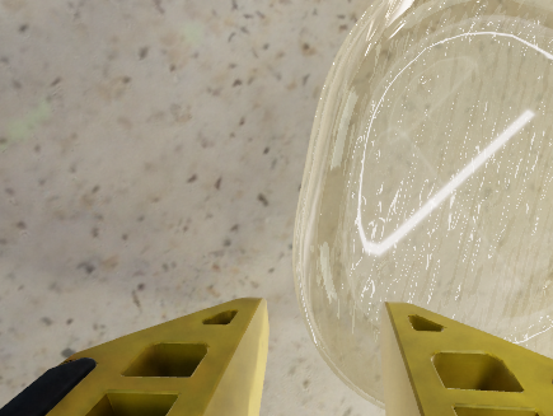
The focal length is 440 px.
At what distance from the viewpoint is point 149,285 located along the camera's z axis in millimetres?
137

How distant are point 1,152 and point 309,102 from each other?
86mm

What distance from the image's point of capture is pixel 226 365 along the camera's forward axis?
0.07 m

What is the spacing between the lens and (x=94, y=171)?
128 millimetres

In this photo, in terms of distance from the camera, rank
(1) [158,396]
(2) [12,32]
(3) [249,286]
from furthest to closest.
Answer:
(3) [249,286]
(2) [12,32]
(1) [158,396]

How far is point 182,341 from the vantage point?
7.5 centimetres

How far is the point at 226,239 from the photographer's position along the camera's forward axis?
0.14 meters

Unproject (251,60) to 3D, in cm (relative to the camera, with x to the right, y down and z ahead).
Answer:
(-0.7, -4.3, 12.7)

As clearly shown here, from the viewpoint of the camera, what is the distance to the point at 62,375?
0.07 metres

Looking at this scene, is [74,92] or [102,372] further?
[74,92]

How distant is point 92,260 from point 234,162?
50mm

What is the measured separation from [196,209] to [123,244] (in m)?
0.02

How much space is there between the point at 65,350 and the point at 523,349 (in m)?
0.12

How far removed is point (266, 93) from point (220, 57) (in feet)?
0.05

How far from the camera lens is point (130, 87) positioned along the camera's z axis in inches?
4.88

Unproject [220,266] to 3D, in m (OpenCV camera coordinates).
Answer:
(-0.017, 0.018, 0.139)

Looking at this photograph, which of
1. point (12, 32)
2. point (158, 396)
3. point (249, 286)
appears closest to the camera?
point (158, 396)

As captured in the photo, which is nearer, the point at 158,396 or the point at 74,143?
the point at 158,396

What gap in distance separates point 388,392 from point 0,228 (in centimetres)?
11.0

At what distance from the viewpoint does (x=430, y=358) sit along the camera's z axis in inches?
2.61

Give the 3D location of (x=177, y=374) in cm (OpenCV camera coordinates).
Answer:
(-1.7, 2.8, 7.9)

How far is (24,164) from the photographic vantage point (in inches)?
4.92

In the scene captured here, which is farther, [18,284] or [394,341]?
[18,284]
